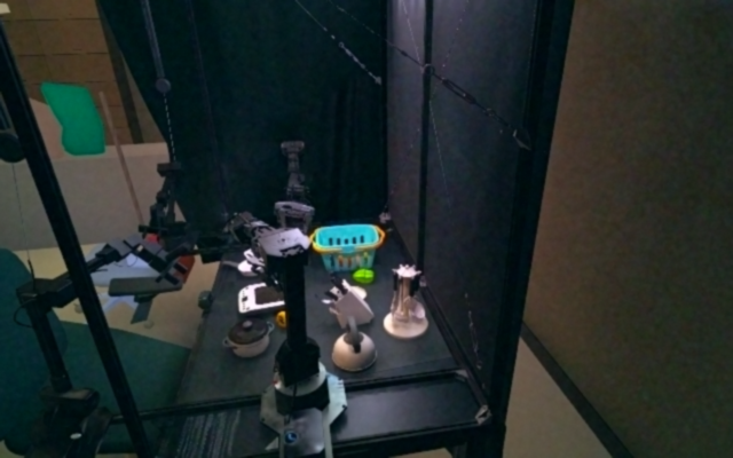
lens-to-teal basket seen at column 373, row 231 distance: 1.6 m
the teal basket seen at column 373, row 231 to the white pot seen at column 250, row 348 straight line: 0.7 m
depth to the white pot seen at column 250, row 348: 1.2 m
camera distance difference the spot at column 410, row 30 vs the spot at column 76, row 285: 0.7 m
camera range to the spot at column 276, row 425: 1.0 m
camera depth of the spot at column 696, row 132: 1.2 m
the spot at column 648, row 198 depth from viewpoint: 1.4 m
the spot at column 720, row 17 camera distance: 1.1 m
